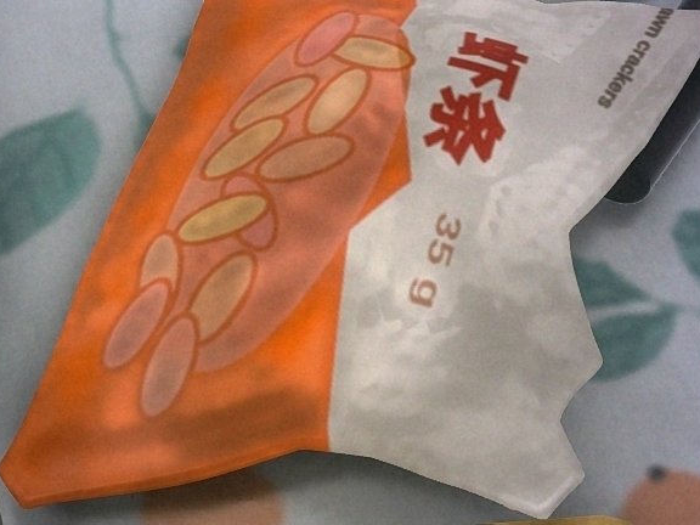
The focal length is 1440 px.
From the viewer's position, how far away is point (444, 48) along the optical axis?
24.7 cm

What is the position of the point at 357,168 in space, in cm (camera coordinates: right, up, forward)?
(0.1, 1.5, 23.0)

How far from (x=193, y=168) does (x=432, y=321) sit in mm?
53

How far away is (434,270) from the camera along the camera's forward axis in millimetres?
224

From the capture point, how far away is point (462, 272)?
224 millimetres

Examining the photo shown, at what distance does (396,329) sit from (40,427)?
0.194 feet

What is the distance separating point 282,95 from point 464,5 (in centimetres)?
4.2

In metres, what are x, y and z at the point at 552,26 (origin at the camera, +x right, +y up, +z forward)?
(0.037, 0.043, 0.261)

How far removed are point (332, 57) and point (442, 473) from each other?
0.079 m

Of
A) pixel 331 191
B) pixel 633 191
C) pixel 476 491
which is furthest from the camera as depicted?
pixel 633 191

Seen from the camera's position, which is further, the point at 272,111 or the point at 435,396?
the point at 272,111

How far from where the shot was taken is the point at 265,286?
0.738ft

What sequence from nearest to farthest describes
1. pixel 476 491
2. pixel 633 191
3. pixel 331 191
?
1. pixel 476 491
2. pixel 331 191
3. pixel 633 191

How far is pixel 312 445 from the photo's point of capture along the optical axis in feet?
0.730

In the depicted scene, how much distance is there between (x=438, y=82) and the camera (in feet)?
0.787

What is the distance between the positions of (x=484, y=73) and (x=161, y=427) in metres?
0.080

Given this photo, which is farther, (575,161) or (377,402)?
(575,161)

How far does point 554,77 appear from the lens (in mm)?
248

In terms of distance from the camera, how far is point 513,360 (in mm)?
216

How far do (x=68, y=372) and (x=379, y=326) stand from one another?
0.171ft

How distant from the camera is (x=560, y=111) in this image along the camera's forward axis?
244mm

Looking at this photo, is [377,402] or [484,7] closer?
[377,402]

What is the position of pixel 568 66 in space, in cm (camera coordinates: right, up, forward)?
(3.8, 3.4, 25.1)
